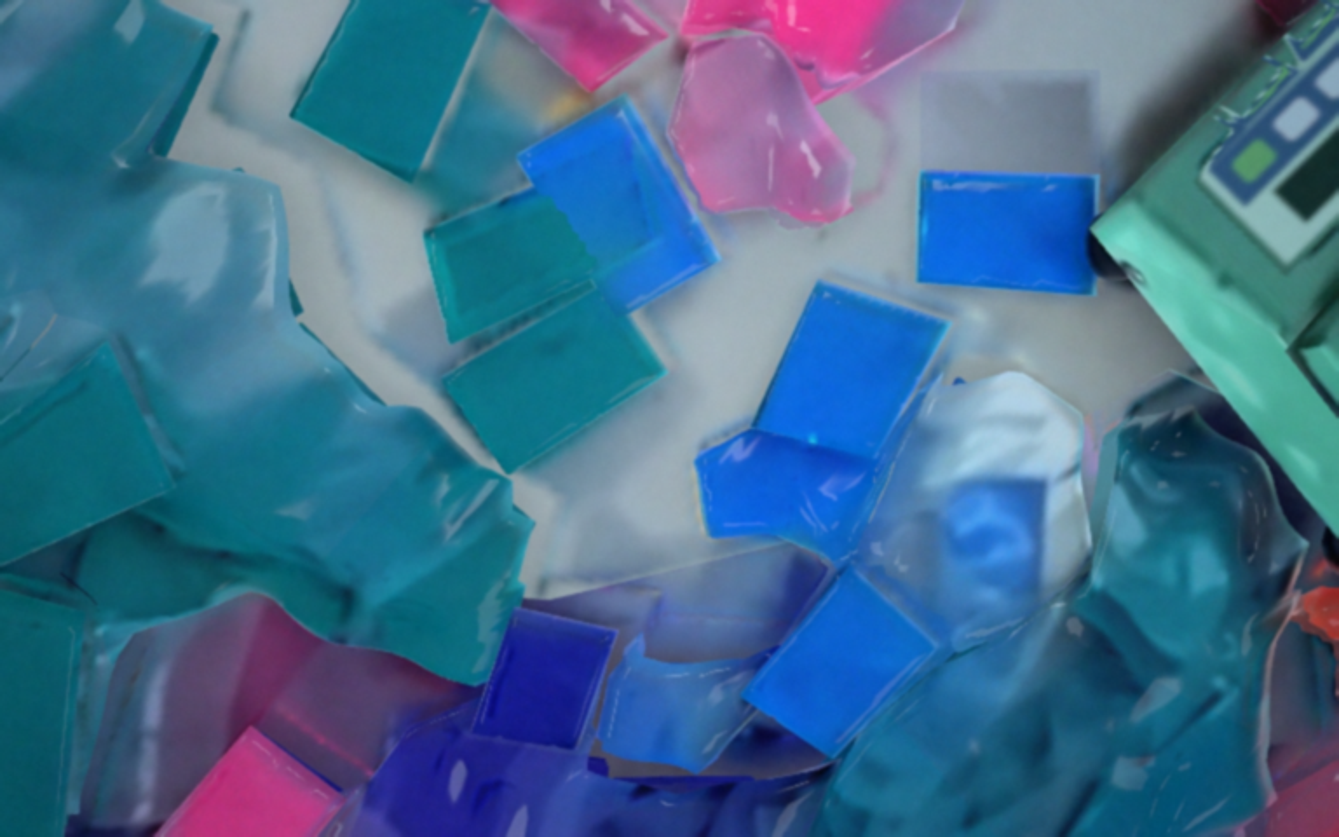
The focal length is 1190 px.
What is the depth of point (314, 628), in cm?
37.9
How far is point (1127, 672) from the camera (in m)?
0.410
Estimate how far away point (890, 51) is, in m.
0.401
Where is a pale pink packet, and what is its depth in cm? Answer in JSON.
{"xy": [766, 114], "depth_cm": 40.5}
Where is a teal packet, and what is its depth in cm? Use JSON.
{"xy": [88, 410], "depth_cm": 34.6}
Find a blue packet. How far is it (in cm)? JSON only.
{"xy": [975, 189], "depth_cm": 42.2}
